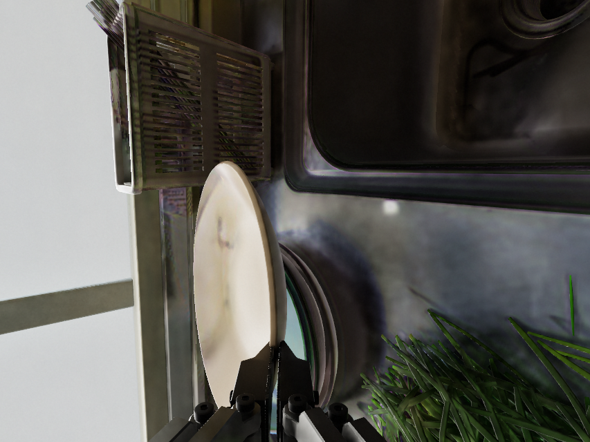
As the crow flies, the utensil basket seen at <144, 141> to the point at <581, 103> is 440 mm.
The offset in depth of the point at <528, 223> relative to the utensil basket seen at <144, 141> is -103 mm.
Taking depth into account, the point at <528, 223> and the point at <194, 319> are 394 mm apart.
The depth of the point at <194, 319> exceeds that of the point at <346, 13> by 85 mm.
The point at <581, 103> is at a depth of 357 mm.
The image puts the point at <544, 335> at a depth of 200 mm.
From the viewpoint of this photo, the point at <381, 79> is 412 mm away.
